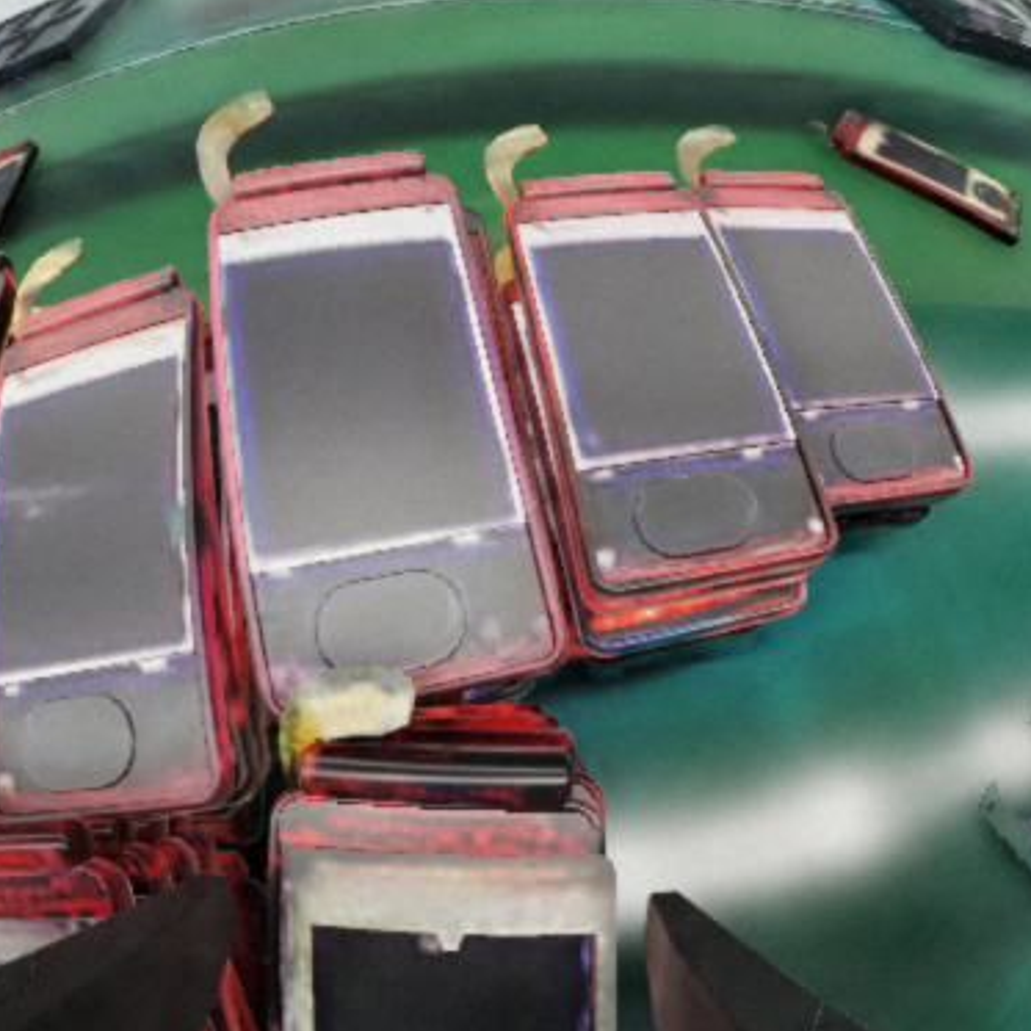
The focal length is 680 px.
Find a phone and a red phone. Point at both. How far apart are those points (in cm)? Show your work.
Phone: pixel (357, 396), depth ≈ 11.9 cm
Red phone: pixel (861, 150), depth ≈ 28.3 cm
Difference across the image ≈ 26.8 cm
Depth difference = 28.3 - 11.9 = 16.4 cm
Distance = √(difference across the image² + depth difference²) = √(26.8² + 16.4²) = 31.4 cm
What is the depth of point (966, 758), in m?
0.159
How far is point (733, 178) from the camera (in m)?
0.181
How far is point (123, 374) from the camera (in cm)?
12.2
